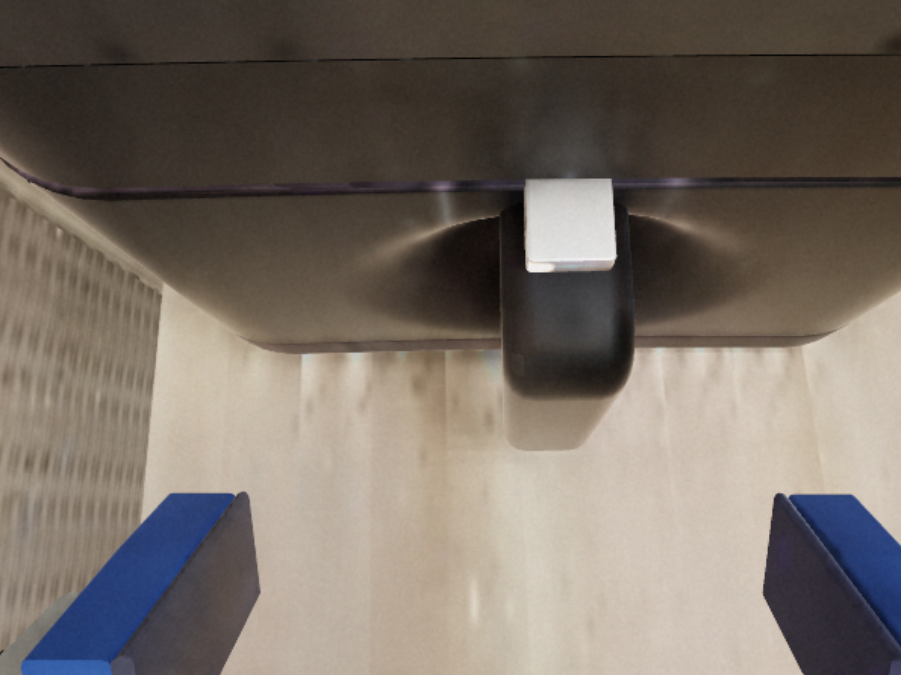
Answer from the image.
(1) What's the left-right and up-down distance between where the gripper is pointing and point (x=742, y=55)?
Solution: 40 mm right / 74 mm up.
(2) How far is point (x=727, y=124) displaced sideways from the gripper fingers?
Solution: 44 mm right.
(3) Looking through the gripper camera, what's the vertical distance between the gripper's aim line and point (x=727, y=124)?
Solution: 62 mm up.
